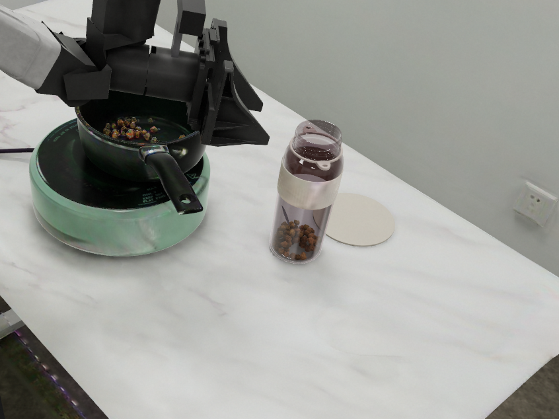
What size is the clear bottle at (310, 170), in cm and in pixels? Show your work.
True size ≈ 20.1 cm
Opposite edges: (289, 262), (323, 120)
Size in pixels = √((323 - 289)² + (262 - 120)²) = 146 px
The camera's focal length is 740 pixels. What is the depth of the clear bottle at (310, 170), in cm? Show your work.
Depth = focal length × true size / size in pixels = 740 × 20.1 / 146 = 101.9 cm
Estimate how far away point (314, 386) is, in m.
0.914
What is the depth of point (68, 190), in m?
1.008
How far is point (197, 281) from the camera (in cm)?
102.8
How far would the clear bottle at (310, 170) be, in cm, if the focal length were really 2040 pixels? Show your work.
Depth = focal length × true size / size in pixels = 2040 × 20.1 / 146 = 280.8 cm
